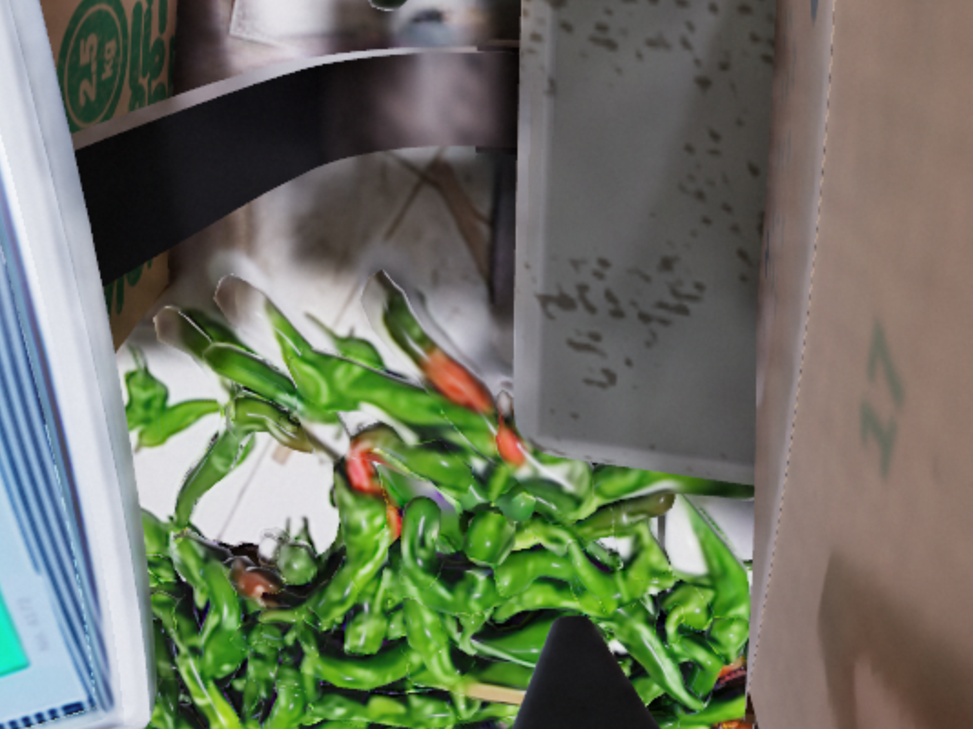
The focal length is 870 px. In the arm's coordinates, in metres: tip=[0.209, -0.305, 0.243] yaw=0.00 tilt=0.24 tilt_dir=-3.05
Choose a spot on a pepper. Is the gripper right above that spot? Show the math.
Pepper: pixel (412, 350)
Going straight down, the gripper lands at: (692, 180)
Offset right in the image ~ -0.152 m
Offset up in the image ~ -0.128 m
Image right, in the arm's axes = (cos(yaw), sin(yaw)) = (cos(0.00), sin(0.00)) = (1.000, 0.000)
Image up, in the arm's axes = (-sin(yaw), cos(yaw)) = (0.000, 1.000)
Move = offset right * image right + offset up * image up = -0.152 * (1.000, 0.000) + (-0.128) * (0.000, 1.000) = (-0.152, -0.128) m
New position = tip + move = (0.209, -0.305) + (-0.152, -0.128) = (0.057, -0.433) m
Distance to move = sqrt((-0.152)**2 + (-0.128)**2) = 0.199 m
Lined up (within 0.02 m)? 0.199 >= 0.02, so no
